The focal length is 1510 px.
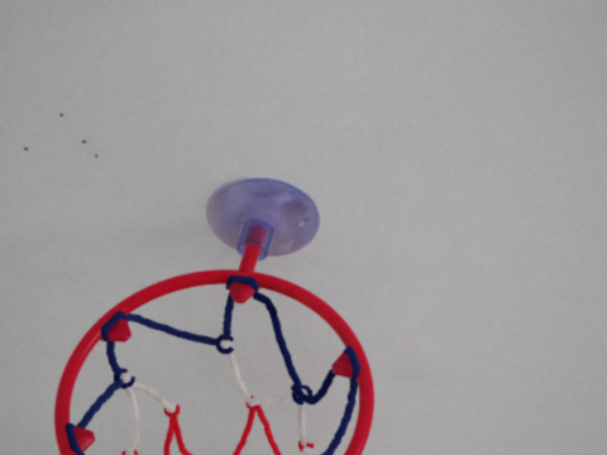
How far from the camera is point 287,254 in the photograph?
547 millimetres

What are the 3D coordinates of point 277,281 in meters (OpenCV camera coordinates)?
(-0.009, 0.018, 0.516)

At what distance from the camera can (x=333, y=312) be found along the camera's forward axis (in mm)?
509

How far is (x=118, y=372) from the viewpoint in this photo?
0.516 meters

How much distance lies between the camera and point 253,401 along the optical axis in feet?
1.809

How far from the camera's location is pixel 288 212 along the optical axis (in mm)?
528

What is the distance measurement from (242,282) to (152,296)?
0.031 meters

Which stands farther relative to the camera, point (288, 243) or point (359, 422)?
point (288, 243)

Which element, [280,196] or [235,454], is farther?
[235,454]

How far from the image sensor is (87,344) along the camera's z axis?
0.502m

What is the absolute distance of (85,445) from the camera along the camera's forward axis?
0.483 metres

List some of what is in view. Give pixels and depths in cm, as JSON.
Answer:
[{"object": "red hoop", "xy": [258, 229], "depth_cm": 52.5}]

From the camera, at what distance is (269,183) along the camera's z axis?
0.521 meters

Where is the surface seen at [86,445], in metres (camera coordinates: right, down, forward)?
(-0.069, 0.070, 0.483)

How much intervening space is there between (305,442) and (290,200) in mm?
86

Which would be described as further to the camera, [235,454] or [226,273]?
[235,454]

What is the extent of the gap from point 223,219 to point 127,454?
0.089 meters

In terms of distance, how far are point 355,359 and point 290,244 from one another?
6.1 cm
